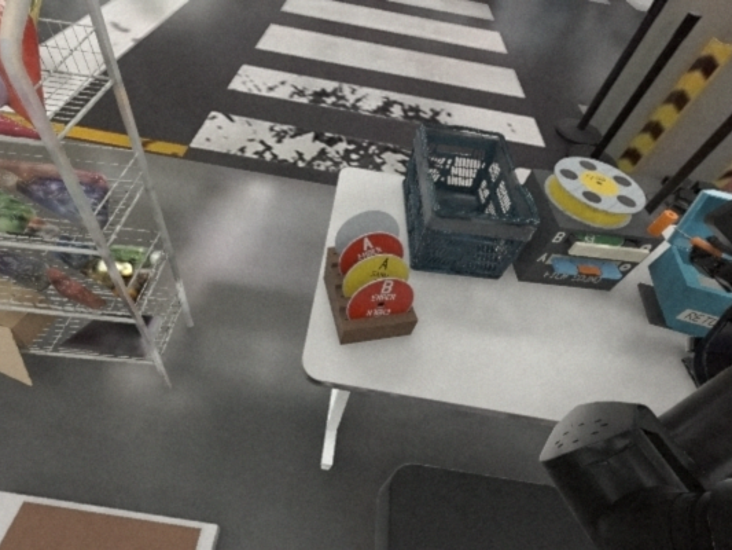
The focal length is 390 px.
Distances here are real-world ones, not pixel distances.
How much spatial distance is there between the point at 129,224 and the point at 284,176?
823mm

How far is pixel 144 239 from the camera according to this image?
168.3cm

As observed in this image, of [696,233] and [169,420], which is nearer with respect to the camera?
[696,233]

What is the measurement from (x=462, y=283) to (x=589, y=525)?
562 mm

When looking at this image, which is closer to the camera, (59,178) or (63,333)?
(59,178)

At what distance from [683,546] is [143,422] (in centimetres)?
138.1

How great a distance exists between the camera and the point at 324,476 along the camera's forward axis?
4.031ft

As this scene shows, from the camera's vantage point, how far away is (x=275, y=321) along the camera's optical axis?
154.8cm

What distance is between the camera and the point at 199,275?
5.307ft

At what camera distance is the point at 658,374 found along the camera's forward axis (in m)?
0.772

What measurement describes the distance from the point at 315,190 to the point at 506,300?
1495 mm

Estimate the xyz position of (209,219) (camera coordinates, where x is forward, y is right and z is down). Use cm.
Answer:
(183.2, -76.2, -27.1)

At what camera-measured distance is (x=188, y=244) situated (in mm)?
1714

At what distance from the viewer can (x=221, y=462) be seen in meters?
1.193

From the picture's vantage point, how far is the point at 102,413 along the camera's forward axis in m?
1.211

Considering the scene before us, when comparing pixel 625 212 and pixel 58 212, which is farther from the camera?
pixel 58 212

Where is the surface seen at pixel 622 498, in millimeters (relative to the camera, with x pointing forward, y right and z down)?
(275, 172, 150)
